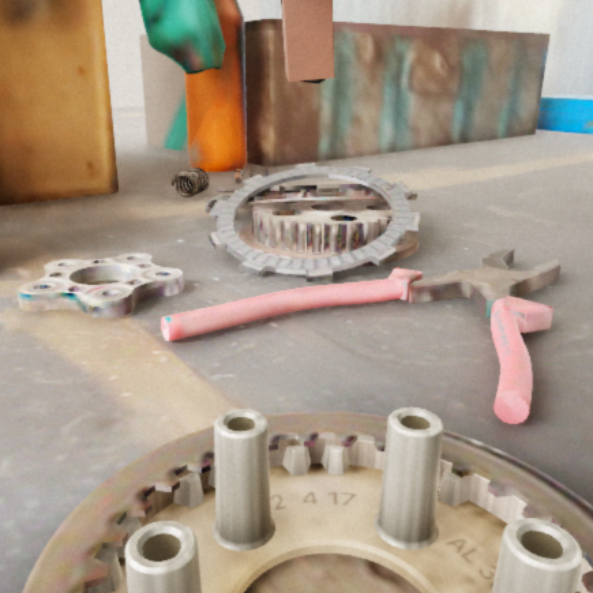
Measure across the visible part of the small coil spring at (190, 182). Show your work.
Real size ≈ 2.9 cm
Opposite edges: (177, 189), (207, 174)
Size in the image = √((207 − 177)² + (189 − 174)²) = 34 px
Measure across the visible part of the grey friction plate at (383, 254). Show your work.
Real size ≈ 11.3 cm
Opposite edges: (218, 216), (418, 228)
Size in the image = √((418 − 218)² + (228 − 216)²) = 200 px
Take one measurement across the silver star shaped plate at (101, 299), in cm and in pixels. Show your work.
Real size ≈ 7.2 cm
Opposite edges: (17, 295), (182, 280)
Size in the image = √((182 − 17)² + (295 − 280)²) = 166 px
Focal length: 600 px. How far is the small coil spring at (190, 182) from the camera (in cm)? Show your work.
Depth = focal length × real size ÷ size in the image = 600 × 2.9 ÷ 34 = 51.2 cm
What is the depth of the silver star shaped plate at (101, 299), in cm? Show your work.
Depth = focal length × real size ÷ size in the image = 600 × 7.2 ÷ 166 = 26.0 cm
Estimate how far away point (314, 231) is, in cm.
32.3
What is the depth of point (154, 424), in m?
0.179
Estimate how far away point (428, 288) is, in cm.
26.7
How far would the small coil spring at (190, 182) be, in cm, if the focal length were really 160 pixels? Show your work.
Depth = focal length × real size ÷ size in the image = 160 × 2.9 ÷ 34 = 13.6 cm
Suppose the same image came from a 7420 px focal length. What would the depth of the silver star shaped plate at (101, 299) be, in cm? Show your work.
Depth = focal length × real size ÷ size in the image = 7420 × 7.2 ÷ 166 = 321.8 cm
